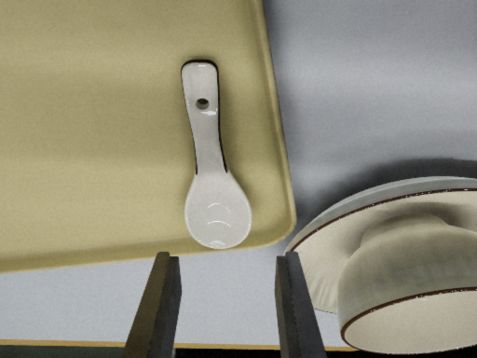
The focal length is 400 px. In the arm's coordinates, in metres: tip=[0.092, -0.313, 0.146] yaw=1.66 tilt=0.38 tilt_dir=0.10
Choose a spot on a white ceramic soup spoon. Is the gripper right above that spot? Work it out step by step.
White ceramic soup spoon: at (205, 216)
Going straight down, the gripper lands at: (229, 101)
Offset right in the image ≈ -0.017 m
Offset up in the image ≈ -0.090 m
Image right, in the arm's axes = (cos(yaw), sin(yaw)) = (cos(1.66), sin(1.66)) = (-0.089, 0.996)
Image up, in the arm's axes = (-sin(yaw), cos(yaw)) = (-0.996, -0.089)
Move = offset right · image right + offset up · image up = -0.017 · (-0.089, 0.996) + (-0.090) · (-0.996, -0.089) = (0.091, -0.009) m
Target = tip + move = (0.092, -0.313) + (0.091, -0.009) = (0.183, -0.322) m
Distance to move = √(0.091² + (-0.009)²) = 0.091 m
Lined up (within 0.02 m)? 0.091 ≥ 0.02, so no
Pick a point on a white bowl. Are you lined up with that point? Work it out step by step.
White bowl: at (425, 277)
Going straight down, the gripper lands at: (229, 101)
Offset right in the image ≈ 0.103 m
Offset up in the image ≈ -0.067 m
Image right, in the arm's axes = (cos(yaw), sin(yaw)) = (cos(1.66), sin(1.66)) = (-0.089, 0.996)
Image up, in the arm's axes = (-sin(yaw), cos(yaw)) = (-0.996, -0.089)
Move = offset right · image right + offset up · image up = 0.103 · (-0.089, 0.996) + (-0.067) · (-0.996, -0.089) = (0.058, 0.109) m
Target = tip + move = (0.092, -0.313) + (0.058, 0.109) = (0.150, -0.204) m
Distance to move = √(0.058² + 0.109²) = 0.123 m
Lined up (within 0.02 m)? 0.123 ≥ 0.02, so no
